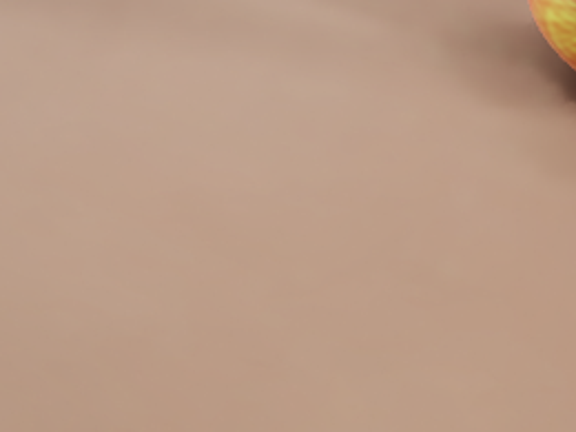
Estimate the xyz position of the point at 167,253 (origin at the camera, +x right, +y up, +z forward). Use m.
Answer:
(-0.030, -0.009, 0.475)

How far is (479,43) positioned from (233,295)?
170mm

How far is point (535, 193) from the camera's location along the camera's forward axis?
1.689ft

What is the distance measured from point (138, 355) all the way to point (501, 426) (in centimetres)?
8.4

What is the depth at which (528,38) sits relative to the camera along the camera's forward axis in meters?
0.60

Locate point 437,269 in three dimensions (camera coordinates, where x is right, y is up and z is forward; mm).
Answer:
(38, -13, 478)

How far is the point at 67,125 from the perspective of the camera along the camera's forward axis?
528mm

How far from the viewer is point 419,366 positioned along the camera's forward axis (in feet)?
1.45

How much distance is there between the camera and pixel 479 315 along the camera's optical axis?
1.512 ft

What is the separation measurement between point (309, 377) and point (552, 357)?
2.35 inches

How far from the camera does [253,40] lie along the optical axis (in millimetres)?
584

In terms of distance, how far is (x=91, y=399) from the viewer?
421 millimetres

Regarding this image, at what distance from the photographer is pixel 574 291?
474 millimetres

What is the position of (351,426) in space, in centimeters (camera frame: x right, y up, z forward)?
(1.4, -4.6, 41.9)

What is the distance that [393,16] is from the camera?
1.993 feet
